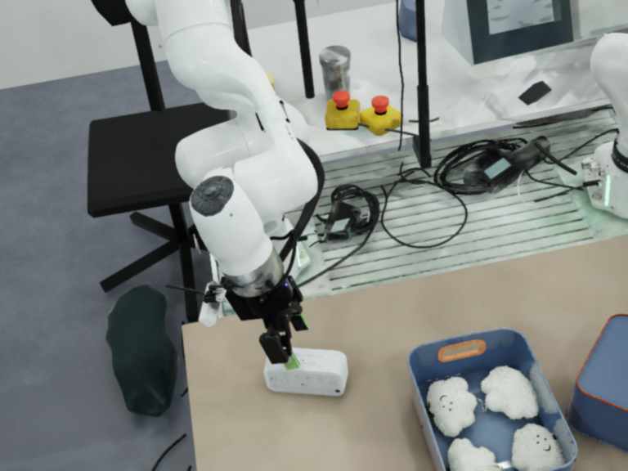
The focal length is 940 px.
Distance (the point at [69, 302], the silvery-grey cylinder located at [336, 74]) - 1.39 m
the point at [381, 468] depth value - 1.48 m
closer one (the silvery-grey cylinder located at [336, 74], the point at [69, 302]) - the silvery-grey cylinder located at [336, 74]
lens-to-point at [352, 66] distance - 2.33 m
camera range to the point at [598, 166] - 2.05 m
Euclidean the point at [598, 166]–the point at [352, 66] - 0.66 m
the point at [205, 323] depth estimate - 1.49 m
